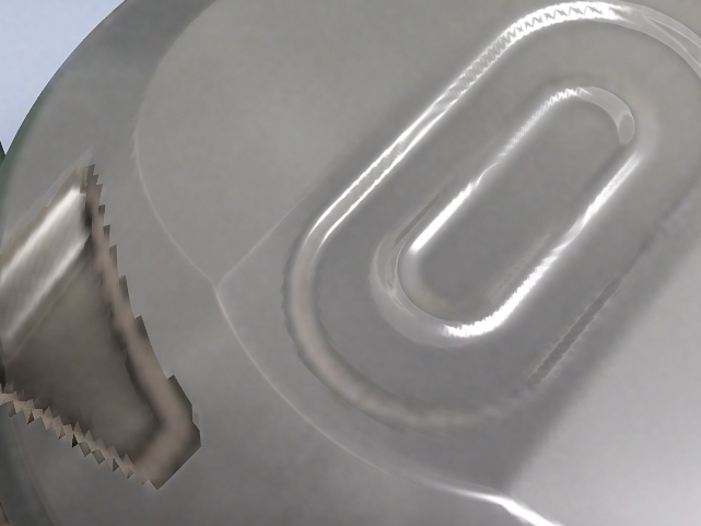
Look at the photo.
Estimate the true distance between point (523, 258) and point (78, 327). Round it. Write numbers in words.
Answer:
Three centimetres
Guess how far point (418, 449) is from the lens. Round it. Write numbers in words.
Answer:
Eight centimetres
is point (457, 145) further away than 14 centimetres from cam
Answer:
No
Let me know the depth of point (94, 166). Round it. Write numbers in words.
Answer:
Ten centimetres
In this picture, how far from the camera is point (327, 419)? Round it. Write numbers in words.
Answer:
Eight centimetres
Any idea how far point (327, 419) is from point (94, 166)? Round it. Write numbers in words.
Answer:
Three centimetres
